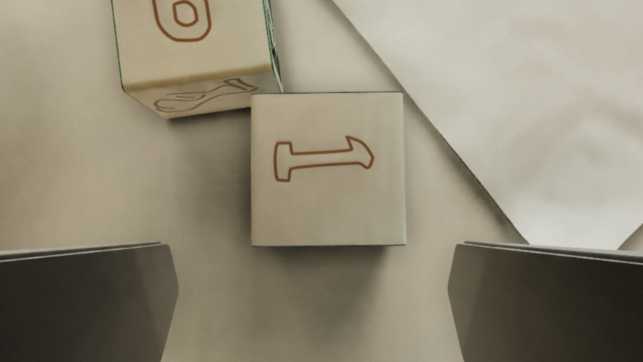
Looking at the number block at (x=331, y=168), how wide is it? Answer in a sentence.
To grasp the number block at (x=331, y=168), the gripper must open about 30 millimetres.
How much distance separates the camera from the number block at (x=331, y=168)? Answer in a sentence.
From where the picture was taken, the number block at (x=331, y=168) is about 110 millimetres away.
